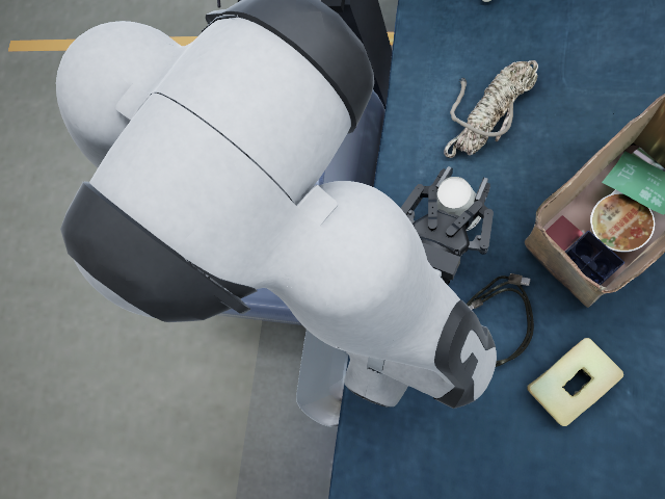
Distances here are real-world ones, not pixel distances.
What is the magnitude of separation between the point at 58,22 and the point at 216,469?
1.737 metres

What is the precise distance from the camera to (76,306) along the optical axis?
1.924 meters

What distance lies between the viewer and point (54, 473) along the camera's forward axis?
1818 millimetres

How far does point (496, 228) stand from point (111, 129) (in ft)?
2.163

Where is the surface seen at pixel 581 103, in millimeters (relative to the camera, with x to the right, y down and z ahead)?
(388, -228, 903)

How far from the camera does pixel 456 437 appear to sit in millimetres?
848

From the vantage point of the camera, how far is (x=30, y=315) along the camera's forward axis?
1.960 metres

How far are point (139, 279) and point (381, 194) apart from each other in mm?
155

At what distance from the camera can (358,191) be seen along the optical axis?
0.361 m

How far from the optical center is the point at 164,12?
6.842ft

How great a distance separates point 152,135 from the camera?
1.012 ft

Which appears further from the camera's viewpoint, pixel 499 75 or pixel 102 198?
pixel 499 75

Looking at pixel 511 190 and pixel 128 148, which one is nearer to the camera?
pixel 128 148

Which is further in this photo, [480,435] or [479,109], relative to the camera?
[479,109]

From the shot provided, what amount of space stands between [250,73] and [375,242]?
0.391ft

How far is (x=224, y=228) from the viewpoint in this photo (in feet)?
1.032

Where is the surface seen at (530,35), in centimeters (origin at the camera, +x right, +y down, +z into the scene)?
(32.4, -34.9, 94.6)
